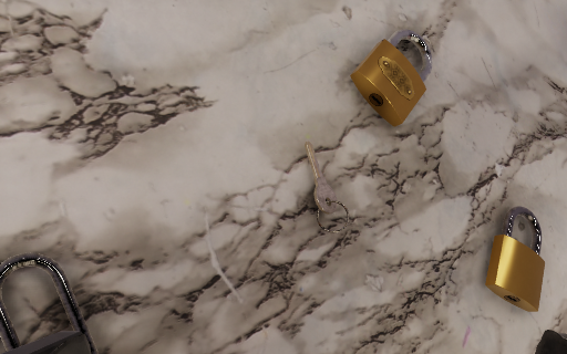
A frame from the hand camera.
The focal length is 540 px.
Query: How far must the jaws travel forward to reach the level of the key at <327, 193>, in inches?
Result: 5.4in
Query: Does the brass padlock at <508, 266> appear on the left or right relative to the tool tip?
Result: right
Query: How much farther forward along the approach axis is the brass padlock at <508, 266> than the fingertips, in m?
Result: 0.146m
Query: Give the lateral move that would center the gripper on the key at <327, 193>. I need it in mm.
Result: right 14mm
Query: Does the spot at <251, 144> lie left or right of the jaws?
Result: left
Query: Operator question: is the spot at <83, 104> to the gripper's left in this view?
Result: yes
